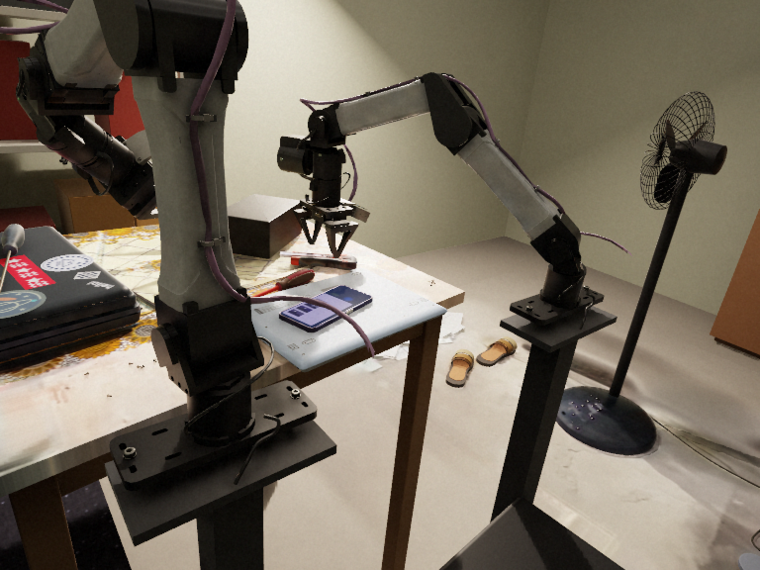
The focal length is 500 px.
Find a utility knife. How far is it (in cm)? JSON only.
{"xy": [317, 258], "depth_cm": 105.8}
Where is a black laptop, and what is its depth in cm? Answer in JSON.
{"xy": [112, 323], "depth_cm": 76.1}
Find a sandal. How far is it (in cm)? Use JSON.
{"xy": [503, 348], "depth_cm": 259.2}
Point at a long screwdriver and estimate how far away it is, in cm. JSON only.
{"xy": [13, 243], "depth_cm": 82.9}
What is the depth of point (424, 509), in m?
1.635
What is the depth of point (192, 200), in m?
0.422
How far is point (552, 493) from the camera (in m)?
1.744
